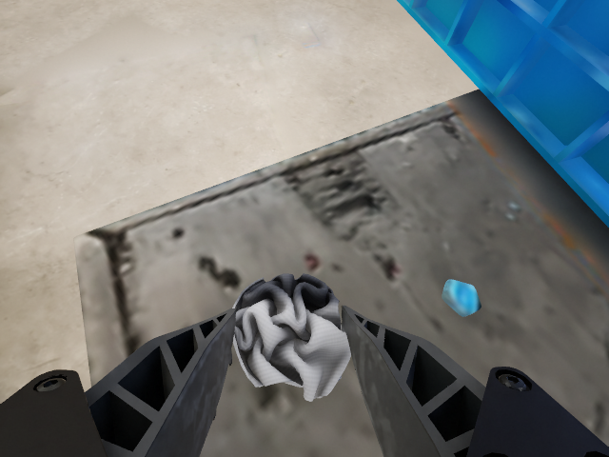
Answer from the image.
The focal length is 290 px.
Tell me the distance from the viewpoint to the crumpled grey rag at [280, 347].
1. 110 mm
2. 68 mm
1.
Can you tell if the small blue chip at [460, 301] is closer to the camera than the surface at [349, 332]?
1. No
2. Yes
1.
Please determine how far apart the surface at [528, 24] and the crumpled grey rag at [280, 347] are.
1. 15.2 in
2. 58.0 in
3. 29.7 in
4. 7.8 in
4.
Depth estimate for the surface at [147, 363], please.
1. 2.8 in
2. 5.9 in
1.
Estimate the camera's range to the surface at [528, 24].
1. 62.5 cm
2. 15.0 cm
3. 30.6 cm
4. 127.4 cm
2.
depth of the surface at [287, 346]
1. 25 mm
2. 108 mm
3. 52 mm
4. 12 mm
2.
